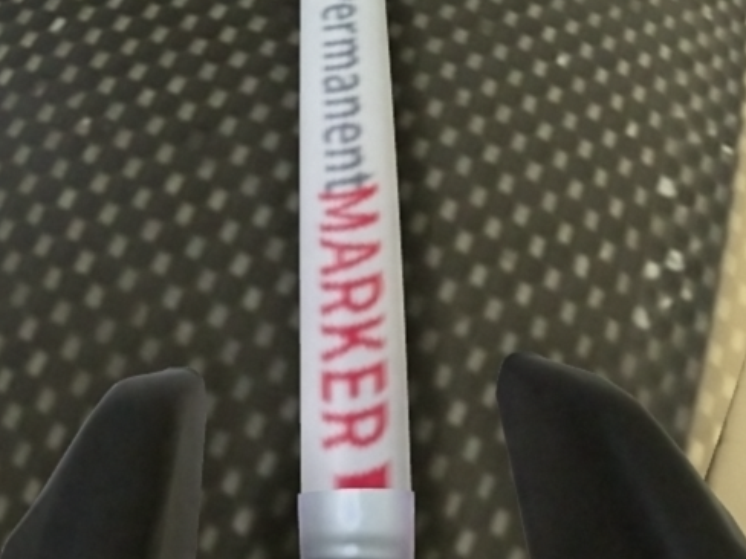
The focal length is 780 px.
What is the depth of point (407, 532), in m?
0.104
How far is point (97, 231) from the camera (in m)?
0.125
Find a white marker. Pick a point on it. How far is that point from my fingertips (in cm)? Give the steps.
Where the fingertips would meet: at (353, 368), depth ≈ 10.5 cm
White marker: at (373, 400), depth ≈ 10.5 cm
Ahead = object depth - fingertip depth = 10.5 - 10.5 = 0.0 cm
Right of the fingertips ≈ 0.3 cm
Down from the fingertips ≈ 0.4 cm
Distance = sqrt(ahead^2 + right^2 + down^2) = sqrt(0.0^2 + 0.3^2 + 0.4^2) = 0.5 cm
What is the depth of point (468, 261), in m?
0.127
